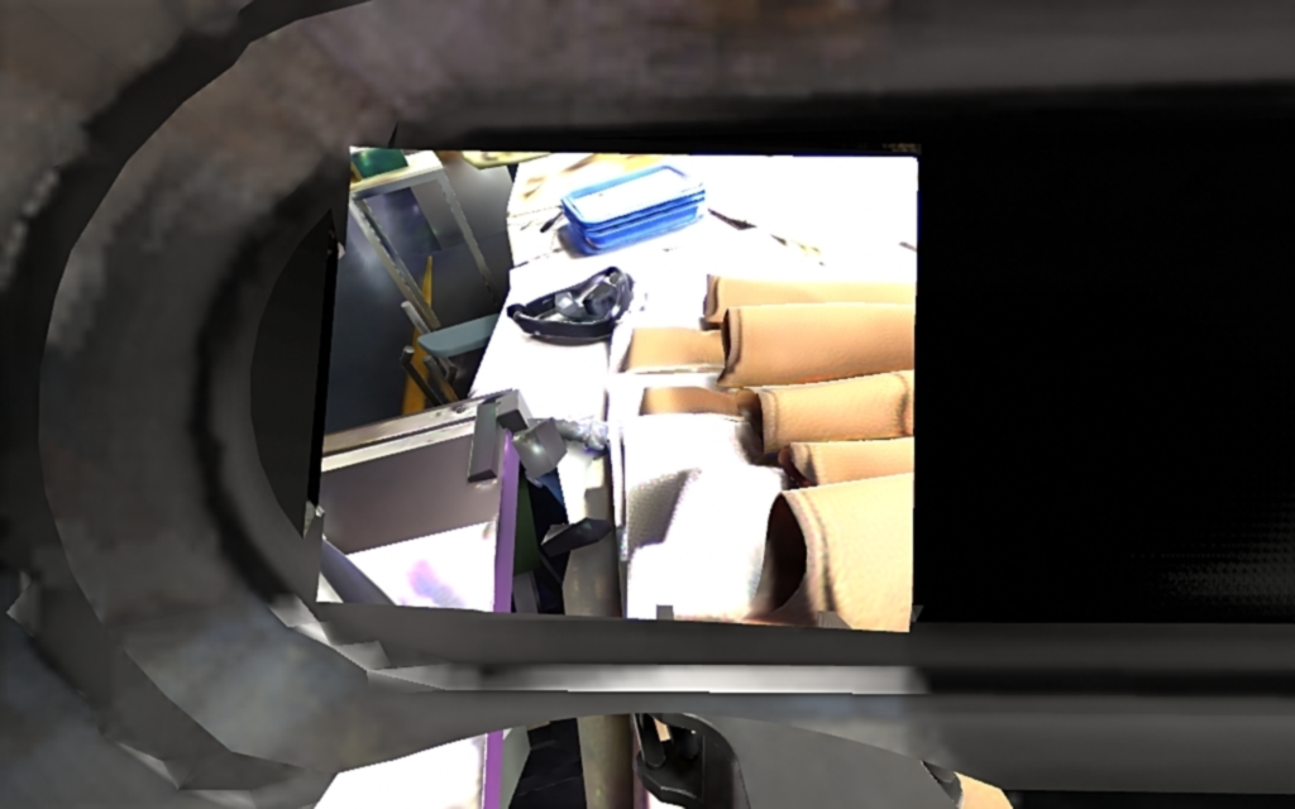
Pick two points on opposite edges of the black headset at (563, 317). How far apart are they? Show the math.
Real size ≈ 17.0 cm
Endpoints: (526, 332), (633, 290)
Size in pixels = √((633 − 526)² + (332 − 290)²) = 115 px
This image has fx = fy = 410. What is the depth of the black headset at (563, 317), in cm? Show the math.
Depth = focal length × real size ÷ size in pixels = 410 × 17.0 ÷ 115 = 60.6 cm
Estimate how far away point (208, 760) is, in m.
0.01
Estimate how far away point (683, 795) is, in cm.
10.6
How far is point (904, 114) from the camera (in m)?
0.02
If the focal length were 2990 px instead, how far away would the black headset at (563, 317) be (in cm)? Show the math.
Depth = focal length × real size ÷ size in pixels = 2990 × 17.0 ÷ 115 = 442.0 cm
